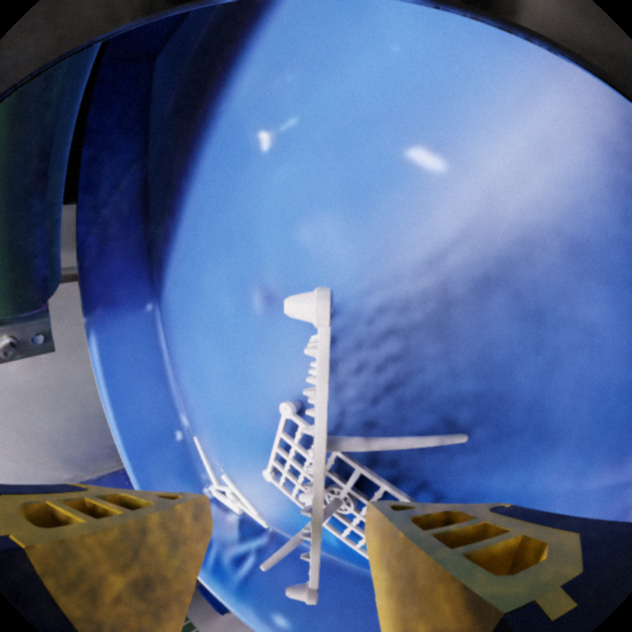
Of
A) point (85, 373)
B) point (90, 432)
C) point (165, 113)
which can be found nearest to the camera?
point (165, 113)

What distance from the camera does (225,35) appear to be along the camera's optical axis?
13.6 centimetres

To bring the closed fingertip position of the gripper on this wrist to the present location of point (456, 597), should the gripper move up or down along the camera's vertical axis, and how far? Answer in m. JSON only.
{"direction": "up", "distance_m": 0.024}

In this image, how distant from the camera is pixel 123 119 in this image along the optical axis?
207 millimetres

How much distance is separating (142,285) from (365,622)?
0.299 metres

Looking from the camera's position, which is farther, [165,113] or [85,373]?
[85,373]

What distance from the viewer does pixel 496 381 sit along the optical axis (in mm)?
81

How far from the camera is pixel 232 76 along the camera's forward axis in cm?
13.6

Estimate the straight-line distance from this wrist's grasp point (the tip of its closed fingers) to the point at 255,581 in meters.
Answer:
0.144

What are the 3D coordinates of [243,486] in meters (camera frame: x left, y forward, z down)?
(0.058, 0.199, 0.137)

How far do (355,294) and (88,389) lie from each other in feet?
3.059

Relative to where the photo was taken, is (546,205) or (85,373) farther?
(85,373)

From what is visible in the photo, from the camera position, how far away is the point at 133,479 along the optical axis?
0.196 metres

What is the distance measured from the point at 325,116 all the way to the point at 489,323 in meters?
0.105

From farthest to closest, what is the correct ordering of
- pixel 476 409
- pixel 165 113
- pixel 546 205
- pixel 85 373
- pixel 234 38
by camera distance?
1. pixel 85 373
2. pixel 165 113
3. pixel 234 38
4. pixel 476 409
5. pixel 546 205

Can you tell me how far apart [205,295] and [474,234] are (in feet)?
0.521

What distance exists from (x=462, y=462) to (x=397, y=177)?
0.357 ft

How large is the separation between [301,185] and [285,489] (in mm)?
162

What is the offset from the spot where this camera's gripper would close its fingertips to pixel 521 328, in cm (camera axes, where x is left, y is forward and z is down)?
(-7.3, 0.7, -5.3)

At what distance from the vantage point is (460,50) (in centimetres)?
6.4

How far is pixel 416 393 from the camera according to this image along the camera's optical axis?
0.101m

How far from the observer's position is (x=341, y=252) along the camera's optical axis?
4.40 inches

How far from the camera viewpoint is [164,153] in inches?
7.95

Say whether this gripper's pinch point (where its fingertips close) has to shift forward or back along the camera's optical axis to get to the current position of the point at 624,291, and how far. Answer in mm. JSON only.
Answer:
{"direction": "back", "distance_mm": 17}

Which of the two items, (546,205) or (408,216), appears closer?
(546,205)

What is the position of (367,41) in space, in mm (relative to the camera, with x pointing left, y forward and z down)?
(-22, 83, -118)

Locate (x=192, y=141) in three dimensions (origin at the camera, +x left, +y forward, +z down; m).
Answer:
(0.090, 0.171, -0.127)
